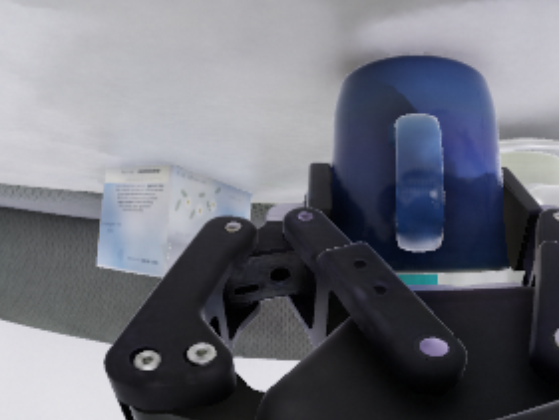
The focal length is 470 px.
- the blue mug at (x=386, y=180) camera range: 12.9 cm
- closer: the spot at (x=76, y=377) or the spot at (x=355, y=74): The spot at (x=355, y=74)
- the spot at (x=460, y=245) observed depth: 12.2 cm
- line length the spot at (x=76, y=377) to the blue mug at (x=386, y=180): 148.5 cm
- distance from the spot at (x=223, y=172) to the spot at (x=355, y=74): 21.9 cm
